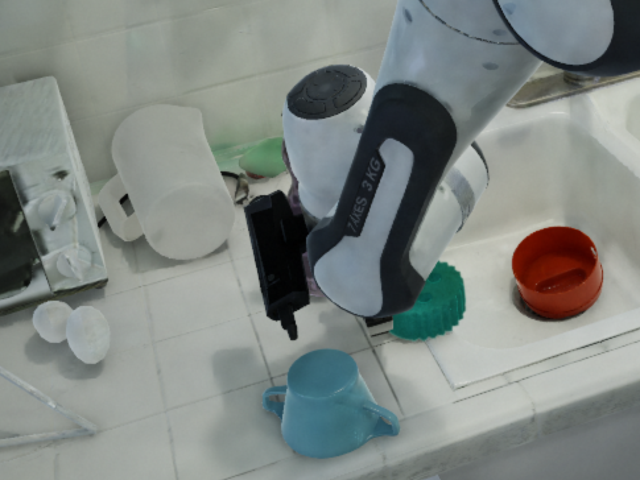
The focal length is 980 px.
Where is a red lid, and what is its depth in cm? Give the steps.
Location: (554, 264)
Edge pixels: (543, 228), (572, 314)
Span in pixels = √((572 − 543)² + (314 − 228)²) = 91 px
True span ≈ 13.4 cm
Distance = focal length × true span / span in pixels = 980 × 13.4 / 91 = 144.3 cm
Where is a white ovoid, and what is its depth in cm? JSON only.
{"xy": [83, 325], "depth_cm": 103.3}
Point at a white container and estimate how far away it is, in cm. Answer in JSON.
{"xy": [195, 206], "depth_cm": 118.2}
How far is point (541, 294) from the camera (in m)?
1.34
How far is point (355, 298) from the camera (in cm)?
76.1
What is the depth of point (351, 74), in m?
0.82
